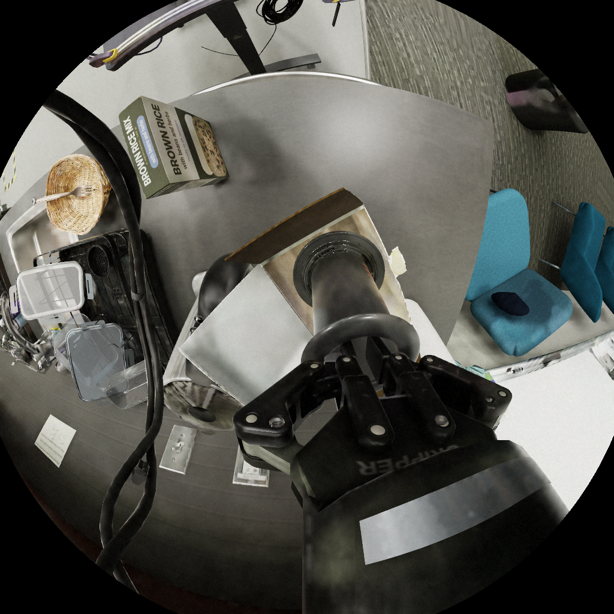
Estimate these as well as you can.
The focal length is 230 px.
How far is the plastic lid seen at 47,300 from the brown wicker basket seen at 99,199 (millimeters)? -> 246
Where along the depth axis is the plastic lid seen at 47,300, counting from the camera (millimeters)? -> 258
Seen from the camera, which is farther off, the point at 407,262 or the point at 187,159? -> point at 407,262
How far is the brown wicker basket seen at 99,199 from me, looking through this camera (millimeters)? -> 286
